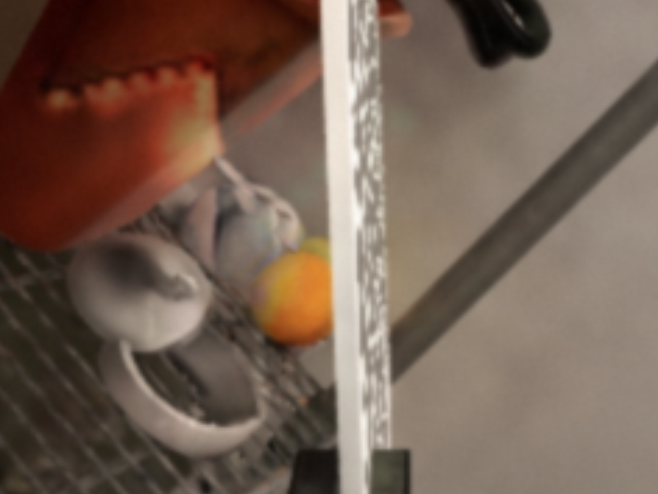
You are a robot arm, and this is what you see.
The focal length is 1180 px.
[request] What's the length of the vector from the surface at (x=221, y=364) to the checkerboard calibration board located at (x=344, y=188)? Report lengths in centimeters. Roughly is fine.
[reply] around 46 centimeters
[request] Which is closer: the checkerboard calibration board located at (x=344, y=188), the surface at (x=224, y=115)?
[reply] the checkerboard calibration board located at (x=344, y=188)
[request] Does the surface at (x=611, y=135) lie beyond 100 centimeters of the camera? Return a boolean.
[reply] false
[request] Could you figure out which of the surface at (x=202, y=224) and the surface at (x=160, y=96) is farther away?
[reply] the surface at (x=202, y=224)
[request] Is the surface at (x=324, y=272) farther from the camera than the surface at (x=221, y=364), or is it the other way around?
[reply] the surface at (x=324, y=272)
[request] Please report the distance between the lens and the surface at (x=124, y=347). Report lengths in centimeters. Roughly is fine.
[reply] around 55 centimeters
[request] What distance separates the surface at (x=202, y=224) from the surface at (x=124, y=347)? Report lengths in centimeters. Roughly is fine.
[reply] around 17 centimeters
